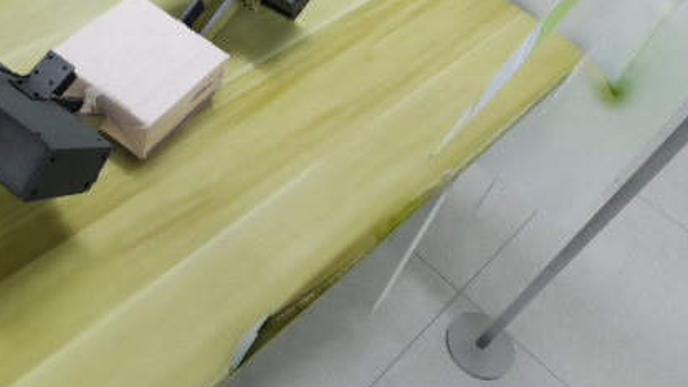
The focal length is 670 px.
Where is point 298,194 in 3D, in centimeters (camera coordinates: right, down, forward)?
(-4.9, -0.1, 66.1)

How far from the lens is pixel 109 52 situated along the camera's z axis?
606mm

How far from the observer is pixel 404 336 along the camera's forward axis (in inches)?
56.76

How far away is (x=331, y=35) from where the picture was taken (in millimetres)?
810

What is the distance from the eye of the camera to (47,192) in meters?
0.447

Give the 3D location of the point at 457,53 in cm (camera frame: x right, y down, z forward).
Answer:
(13.4, -17.6, 84.3)

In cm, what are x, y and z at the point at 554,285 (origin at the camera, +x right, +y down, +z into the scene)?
(45.7, 19.7, 161.2)

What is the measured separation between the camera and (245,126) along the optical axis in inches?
27.35

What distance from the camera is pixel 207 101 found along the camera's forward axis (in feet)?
2.302

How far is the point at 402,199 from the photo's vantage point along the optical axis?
69.0cm

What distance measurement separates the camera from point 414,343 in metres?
1.439

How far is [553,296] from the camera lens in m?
1.592

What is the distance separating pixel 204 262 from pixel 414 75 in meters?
0.356
